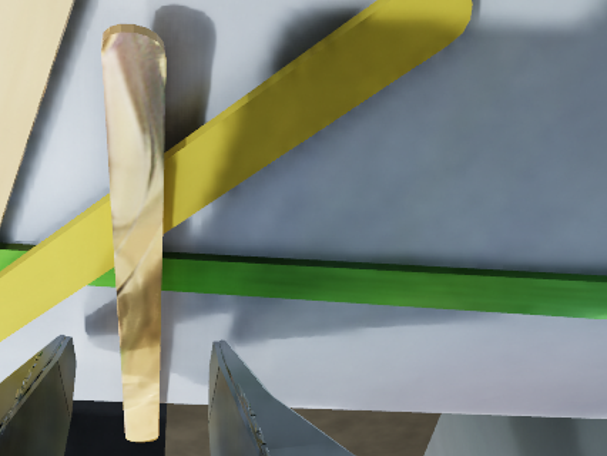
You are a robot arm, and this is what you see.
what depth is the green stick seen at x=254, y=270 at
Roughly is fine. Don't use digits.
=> Thirteen centimetres
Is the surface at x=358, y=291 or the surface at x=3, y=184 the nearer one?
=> The surface at x=3, y=184
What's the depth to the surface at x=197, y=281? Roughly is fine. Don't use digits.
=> Thirteen centimetres
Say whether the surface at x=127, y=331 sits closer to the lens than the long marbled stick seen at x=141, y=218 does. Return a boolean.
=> False
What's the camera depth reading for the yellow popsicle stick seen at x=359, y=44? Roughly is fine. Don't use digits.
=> Ten centimetres
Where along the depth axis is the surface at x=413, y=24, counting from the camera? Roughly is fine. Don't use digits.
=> Ten centimetres
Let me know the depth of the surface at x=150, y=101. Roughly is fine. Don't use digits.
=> Nine centimetres
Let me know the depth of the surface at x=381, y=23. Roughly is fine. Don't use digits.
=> Ten centimetres
